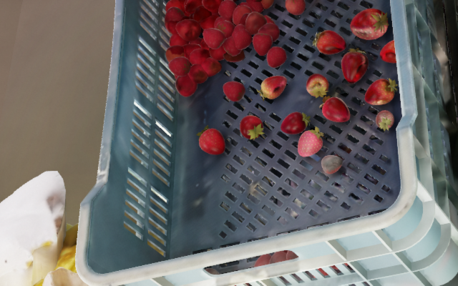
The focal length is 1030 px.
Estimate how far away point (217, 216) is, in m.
1.286
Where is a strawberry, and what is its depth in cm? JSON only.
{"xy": [278, 84], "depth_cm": 131.5}
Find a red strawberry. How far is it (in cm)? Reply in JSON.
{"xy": [335, 43], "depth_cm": 130.3}
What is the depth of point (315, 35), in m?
1.356
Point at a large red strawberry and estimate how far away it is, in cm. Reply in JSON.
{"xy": [374, 26], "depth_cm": 127.3}
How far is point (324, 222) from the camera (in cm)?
120.6
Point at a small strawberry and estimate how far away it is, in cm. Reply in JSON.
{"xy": [383, 116], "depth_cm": 121.0}
